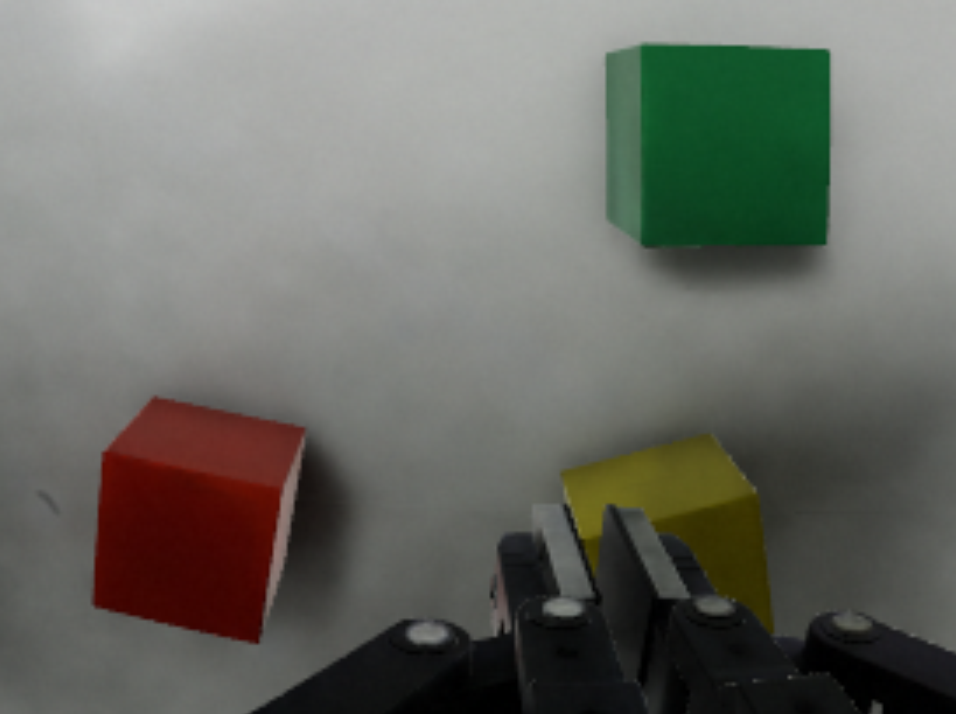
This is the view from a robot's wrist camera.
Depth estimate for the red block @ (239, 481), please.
24.3 cm or so.
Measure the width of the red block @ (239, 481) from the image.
5.2 cm or so.
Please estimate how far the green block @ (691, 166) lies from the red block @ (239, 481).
About 13.8 cm apart.
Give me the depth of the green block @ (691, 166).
22.1 cm, roughly.
